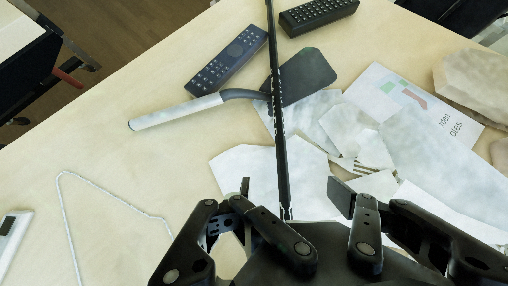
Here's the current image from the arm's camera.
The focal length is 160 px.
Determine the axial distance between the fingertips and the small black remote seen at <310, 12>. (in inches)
8.5
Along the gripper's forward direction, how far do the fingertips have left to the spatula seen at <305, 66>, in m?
0.142
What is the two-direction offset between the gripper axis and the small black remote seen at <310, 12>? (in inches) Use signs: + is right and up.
(3.0, 10.4)
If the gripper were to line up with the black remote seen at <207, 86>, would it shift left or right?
left
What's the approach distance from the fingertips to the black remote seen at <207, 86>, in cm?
13.7
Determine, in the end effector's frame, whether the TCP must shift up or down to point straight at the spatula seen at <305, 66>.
up
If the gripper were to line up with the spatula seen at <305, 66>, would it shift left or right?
right
